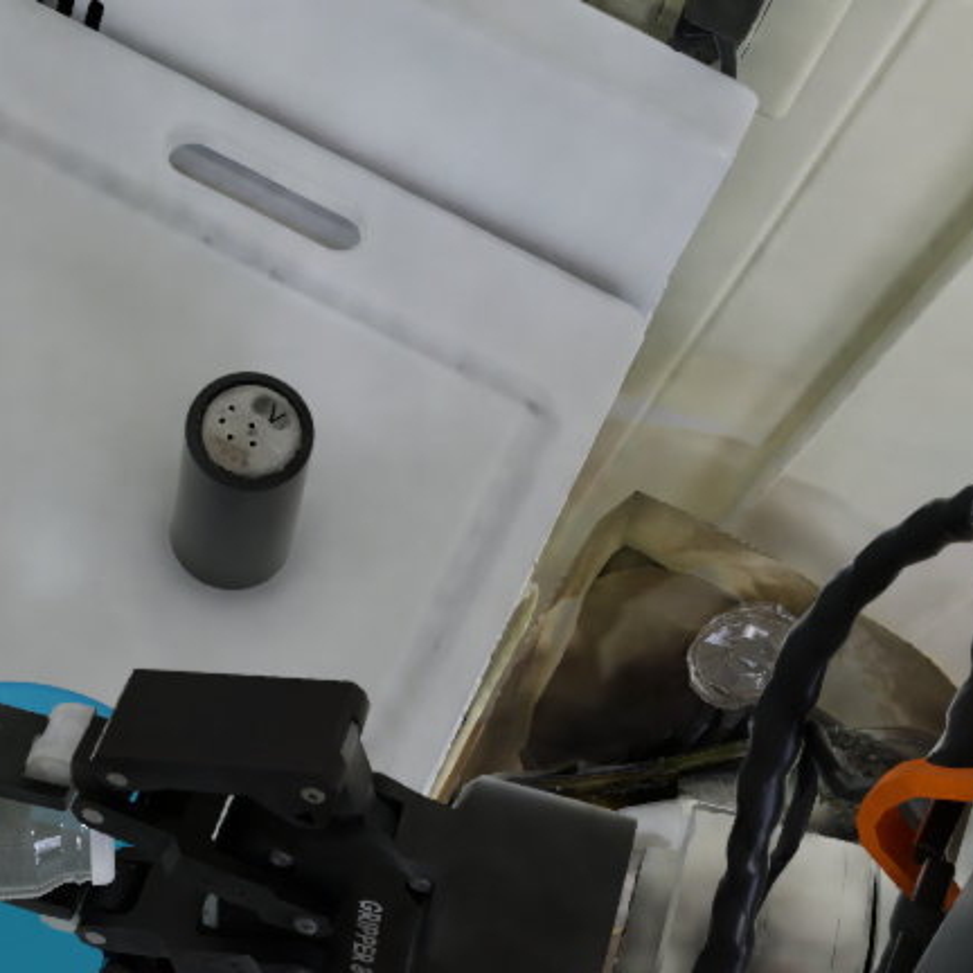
**How far should the jaws open to grab the black cylindrical shaker at <242, 420>? Use a full sentence.**
To fit around the black cylindrical shaker at <242, 420>, the fingers should spread 38mm.

**Let me know the depth of the black cylindrical shaker at <242, 420>. Use a full sentence.**
The camera is separated from the black cylindrical shaker at <242, 420> by 624mm.

